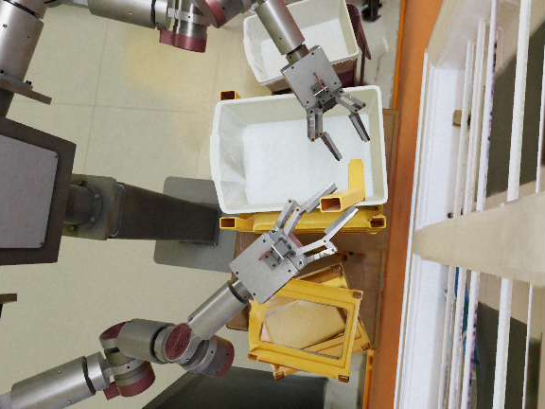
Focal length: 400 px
Need the farther of pixel x=293, y=99 and the yellow post at x=339, y=204 from the camera.
That's pixel x=293, y=99.

Is pixel x=313, y=303 farther from the camera than pixel x=31, y=24?
Yes.

how far apart pixel x=260, y=3 and the yellow post at x=339, y=204
In cm, please.
roughly 36.6 cm

distance from pixel x=313, y=303 to pixel x=255, y=44? In cm, please.
About 92.4 cm.

depth of pixel x=275, y=313
In cm, please.
I'd estimate 139.4 cm.

